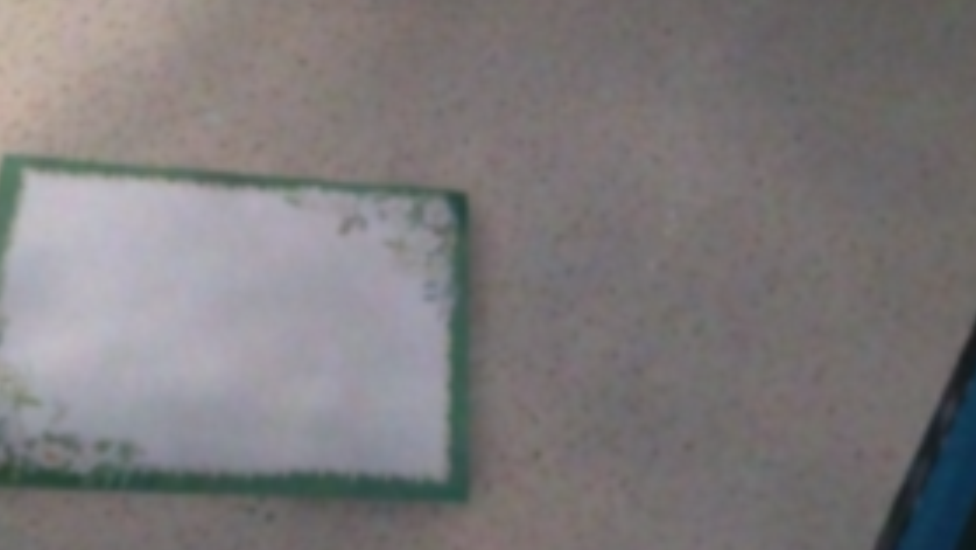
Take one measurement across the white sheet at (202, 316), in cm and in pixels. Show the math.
Physical size ≈ 16.8 cm
Edge pixels: (195, 493), (208, 172)
Size in pixels = √((208 - 195)² + (493 - 172)²) = 321 px
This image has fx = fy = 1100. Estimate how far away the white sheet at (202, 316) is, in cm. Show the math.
Depth = focal length · physical size / size in pixels = 1100 · 16.8 / 321 = 57.6 cm
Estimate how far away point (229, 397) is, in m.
0.541
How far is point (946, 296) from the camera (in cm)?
64.6
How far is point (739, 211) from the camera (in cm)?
64.9
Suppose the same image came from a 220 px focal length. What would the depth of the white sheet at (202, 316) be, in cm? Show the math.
Depth = focal length · physical size / size in pixels = 220 · 16.8 / 321 = 11.5 cm
